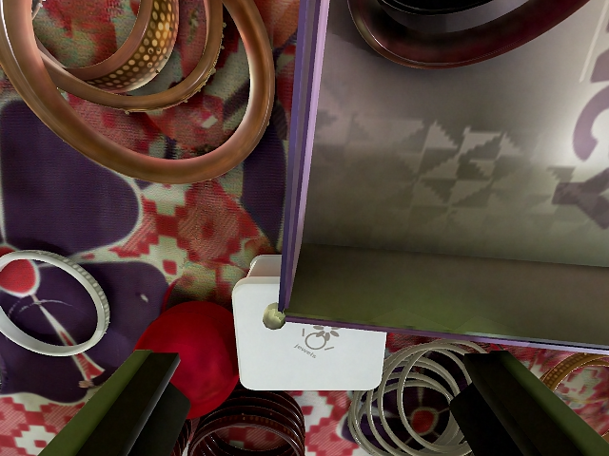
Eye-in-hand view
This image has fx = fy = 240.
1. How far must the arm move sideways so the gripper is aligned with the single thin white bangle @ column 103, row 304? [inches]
4.4 to the left
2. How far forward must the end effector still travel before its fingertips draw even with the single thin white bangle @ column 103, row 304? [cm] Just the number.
4.3
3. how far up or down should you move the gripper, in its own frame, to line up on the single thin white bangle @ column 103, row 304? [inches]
0.7 down
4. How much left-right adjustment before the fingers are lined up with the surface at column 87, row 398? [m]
0.144 to the left
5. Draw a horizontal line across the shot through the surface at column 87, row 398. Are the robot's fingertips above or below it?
Above.
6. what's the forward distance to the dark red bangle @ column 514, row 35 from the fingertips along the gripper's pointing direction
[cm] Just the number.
3.0
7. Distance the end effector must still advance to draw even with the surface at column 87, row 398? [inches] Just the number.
1.7
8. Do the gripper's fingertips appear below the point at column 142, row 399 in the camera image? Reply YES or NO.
NO.
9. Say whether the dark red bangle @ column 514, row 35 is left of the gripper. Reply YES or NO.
NO.
